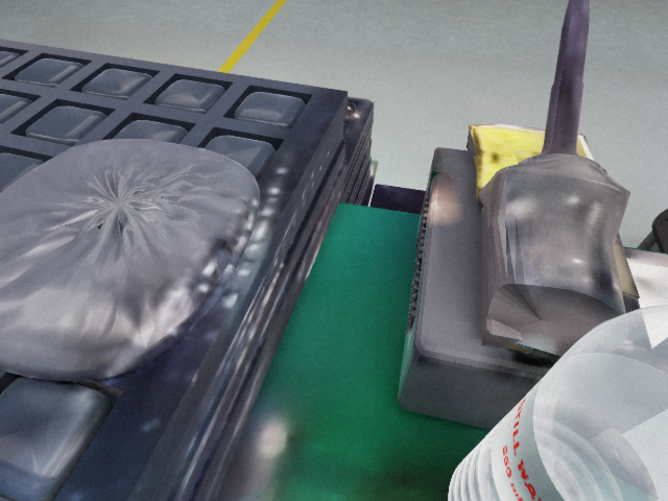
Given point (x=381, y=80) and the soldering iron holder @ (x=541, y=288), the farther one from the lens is point (x=381, y=80).
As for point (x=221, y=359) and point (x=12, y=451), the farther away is point (x=221, y=359).
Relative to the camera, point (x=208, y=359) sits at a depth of 19.2 centimeters.
